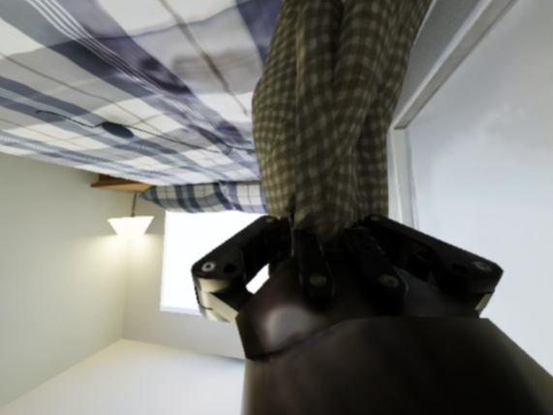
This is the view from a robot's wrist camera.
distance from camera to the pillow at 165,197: 142.1 centimetres
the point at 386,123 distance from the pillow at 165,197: 156.7 centimetres
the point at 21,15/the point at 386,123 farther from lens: the point at 21,15
